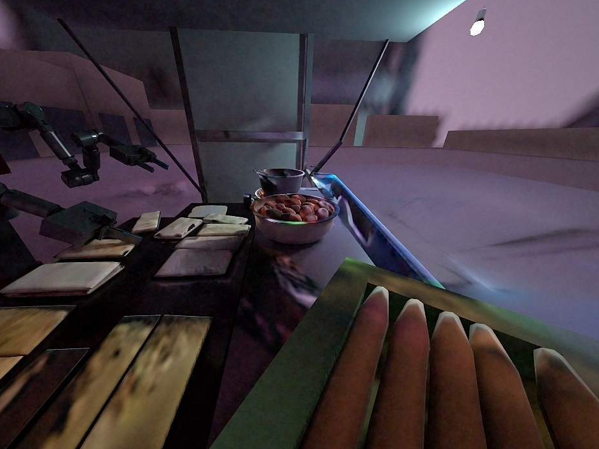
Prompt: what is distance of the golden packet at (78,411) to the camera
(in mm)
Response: Roughly 204 mm from the viewpoint.

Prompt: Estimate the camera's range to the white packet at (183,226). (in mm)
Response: Its depth is about 655 mm.

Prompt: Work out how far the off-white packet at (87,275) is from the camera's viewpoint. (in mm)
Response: The camera is 390 mm from the off-white packet at (87,275).

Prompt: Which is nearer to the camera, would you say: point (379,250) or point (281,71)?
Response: I'd say point (379,250).

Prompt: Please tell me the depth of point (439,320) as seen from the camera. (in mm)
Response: That's 243 mm.

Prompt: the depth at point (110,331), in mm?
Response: Close to 298 mm.

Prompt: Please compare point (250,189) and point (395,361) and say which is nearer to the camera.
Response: Point (395,361) is nearer.

